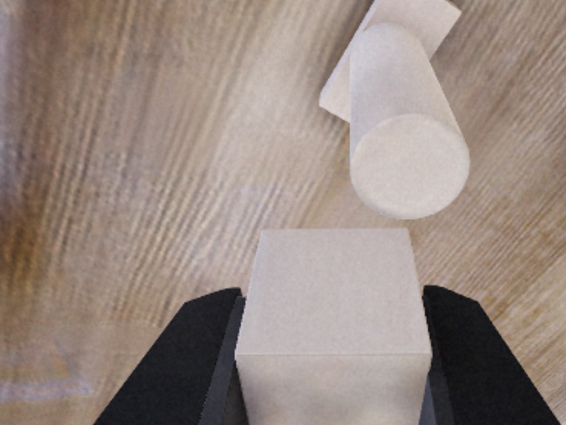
1. please estimate depth for the surface at (109, 74)
A) 110 millimeters
B) 229 millimeters
B
2. Estimate depth: the surface at (332, 88).
A) 139 millimeters
B) 203 millimeters
B
3. Camera distance of the wooden cylinder at (399, 111)?
A) 241 millimeters
B) 516 millimeters
C) 113 millimeters
C
4. Report the point-to-point distance between the flat wooden block at (430, 8) and the wooden cylinder at (399, 111).
A) 91 millimeters
B) 181 millimeters
A
